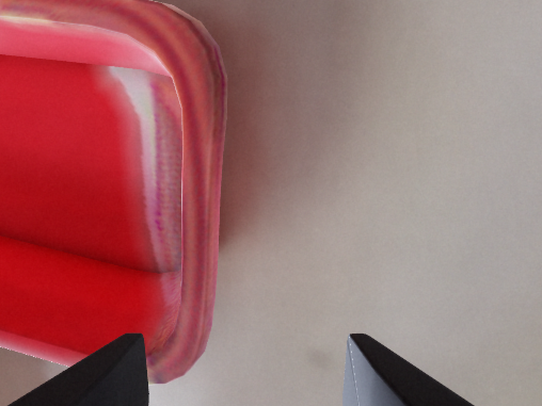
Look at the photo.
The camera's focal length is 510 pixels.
the spot at [165, 289] depth ... 22.1 cm
d(the spot at [165, 289], the spot at [198, 46]) ... 11.5 cm
the spot at [198, 46] camera distance ... 14.4 cm
camera range to the spot at [58, 226] ... 23.3 cm
distance between the spot at [58, 226] and the spot at [111, 261] ... 3.0 cm
